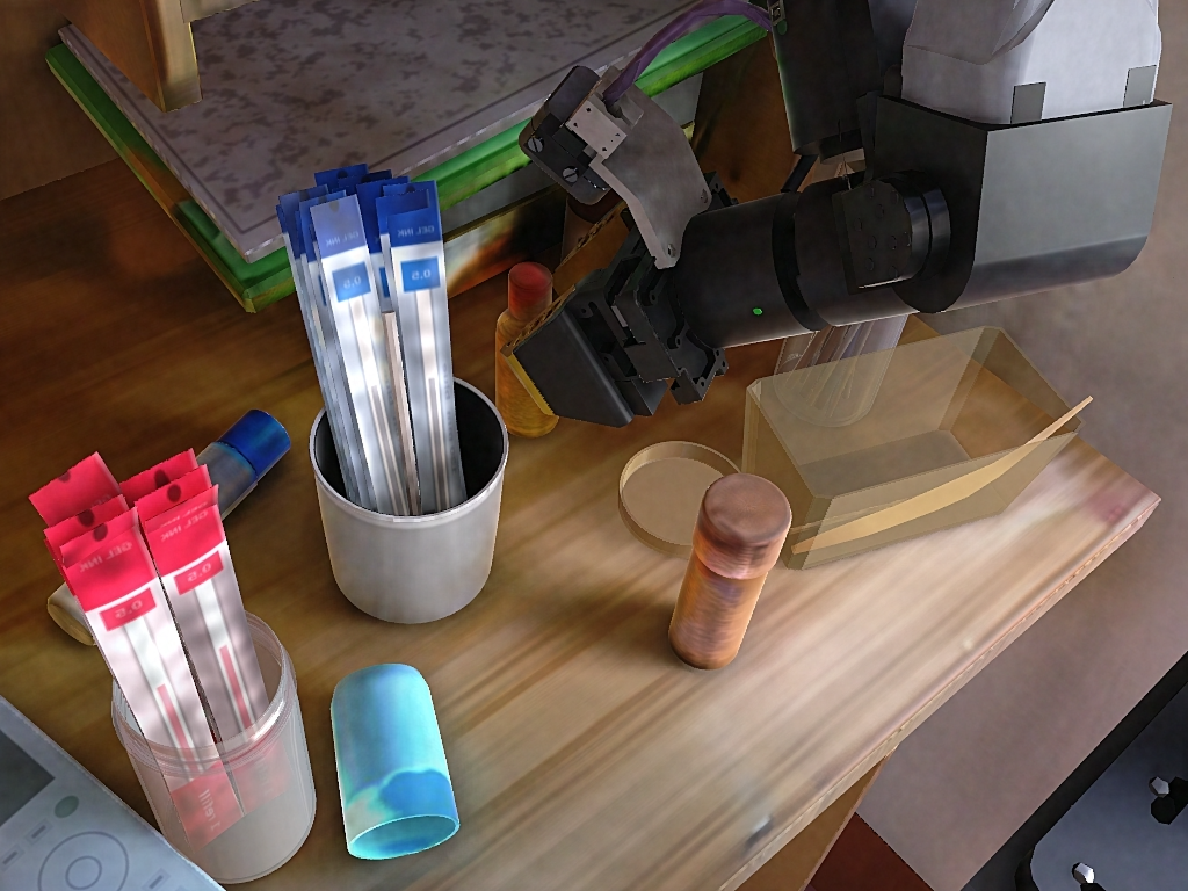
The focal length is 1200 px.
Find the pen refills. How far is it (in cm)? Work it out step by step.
Location: (420, 318)
Edges: (404, 350), (450, 344)
Size in the image = √((450 − 404)² + (350 − 344)²) = 46 px
True size ≈ 1.9 cm
Distance from the camera = focal length × true size / size in the image = 1200 × 1.9 / 46 = 49.6 cm
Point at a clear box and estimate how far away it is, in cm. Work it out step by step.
Location: (870, 415)
Edges: (886, 349), (937, 531)
Size in the image = √((937 − 886)² + (531 − 349)²) = 189 px
True size ≈ 9.1 cm
Distance from the camera = focal length × true size / size in the image = 1200 × 9.1 / 189 = 57.8 cm
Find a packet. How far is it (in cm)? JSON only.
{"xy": [143, 652], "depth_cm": 36.4}
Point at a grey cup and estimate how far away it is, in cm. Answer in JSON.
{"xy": [453, 548], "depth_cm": 48.0}
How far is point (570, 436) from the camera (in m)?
0.599
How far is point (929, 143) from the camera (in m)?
0.366
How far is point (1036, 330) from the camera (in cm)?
70.7
